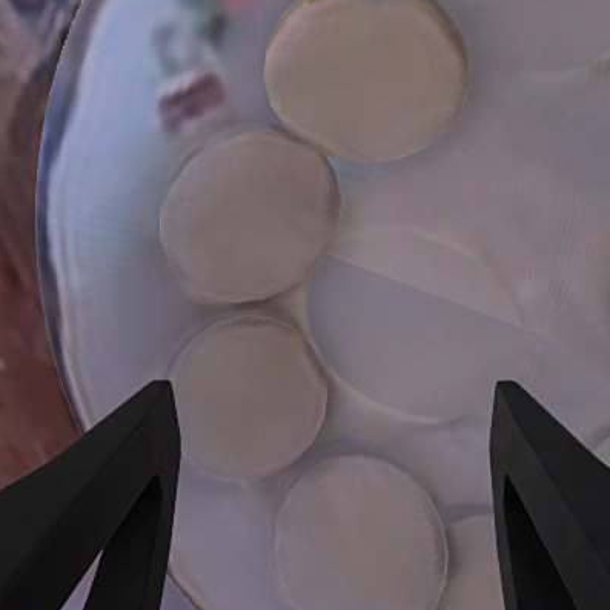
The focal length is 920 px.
distance the round disc at 344,80 to pixel 312,335 (centimeters) = 7.0
proximity winner pixel 541,155 vs pixel 480,535 = pixel 541,155
the round disc at 344,80 depth value (centimeters) = 17.9
depth separation pixel 206,60 to pixel 312,335 (centimeters) = 4.4
pixel 272,168 range from camera (centimeters) = 19.6
